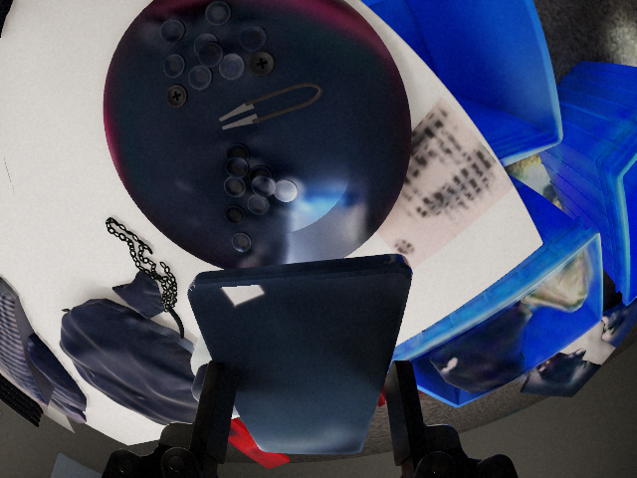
Give the range difference of the spot at pixel (545, 313) relative to the blue phone at (297, 394). [m] Digits only.
=> 0.794
Distance of the button at (257, 40) from camera < 0.3 m?
=> Yes
The small thread snips at (248, 105) closer than 0.23 m to the lens?
=> Yes
how far is it the blue phone at (297, 394) to the spot at pixel (208, 28)
[m] Digits only.
=> 0.226
